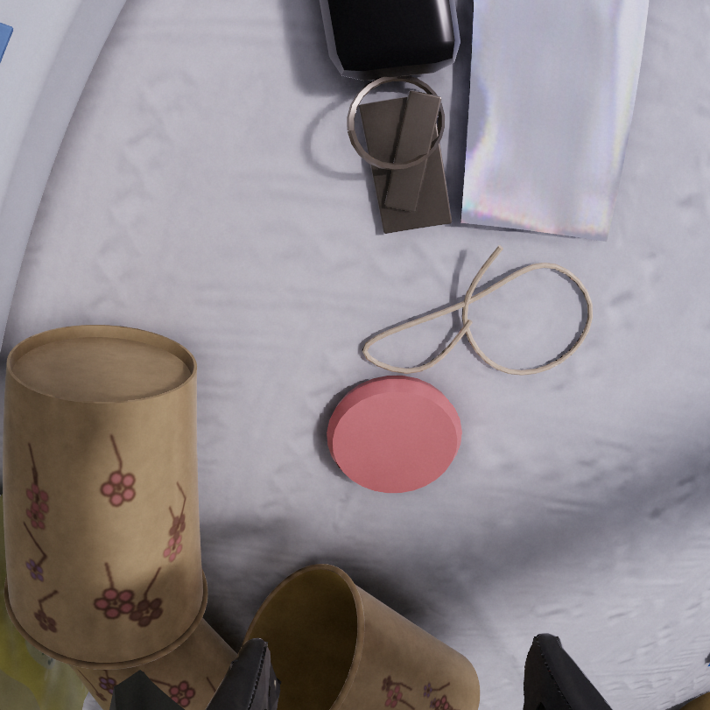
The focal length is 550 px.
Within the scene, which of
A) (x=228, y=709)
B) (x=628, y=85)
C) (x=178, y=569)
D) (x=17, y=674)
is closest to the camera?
(x=228, y=709)

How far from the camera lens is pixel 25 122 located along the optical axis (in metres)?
0.105

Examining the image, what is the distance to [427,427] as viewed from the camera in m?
0.160

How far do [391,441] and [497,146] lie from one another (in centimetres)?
8.9

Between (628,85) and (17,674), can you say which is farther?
(17,674)

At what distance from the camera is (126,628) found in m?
0.130

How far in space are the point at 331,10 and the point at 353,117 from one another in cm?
2.6

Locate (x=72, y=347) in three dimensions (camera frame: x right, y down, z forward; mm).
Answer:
(-80, -4, 143)

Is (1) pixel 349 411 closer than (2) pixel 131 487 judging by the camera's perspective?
No

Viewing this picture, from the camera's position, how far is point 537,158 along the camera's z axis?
129 mm

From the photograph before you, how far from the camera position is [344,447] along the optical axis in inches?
6.48

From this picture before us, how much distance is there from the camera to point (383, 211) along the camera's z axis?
13.8 cm

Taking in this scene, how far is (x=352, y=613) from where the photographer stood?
212 millimetres

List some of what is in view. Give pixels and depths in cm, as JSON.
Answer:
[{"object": "white strip", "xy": [554, 14], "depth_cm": 11.2}, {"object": "brown printed paper cup", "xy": [79, 455], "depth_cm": 11.3}, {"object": "pink round disc", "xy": [419, 440], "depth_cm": 16.2}, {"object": "black car key", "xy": [401, 38], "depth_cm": 10.7}]

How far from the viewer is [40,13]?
0.300 feet

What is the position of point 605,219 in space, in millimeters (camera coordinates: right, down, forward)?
(68, -39, 137)

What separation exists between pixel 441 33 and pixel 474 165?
3.5 centimetres

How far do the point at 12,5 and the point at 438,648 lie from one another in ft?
0.799
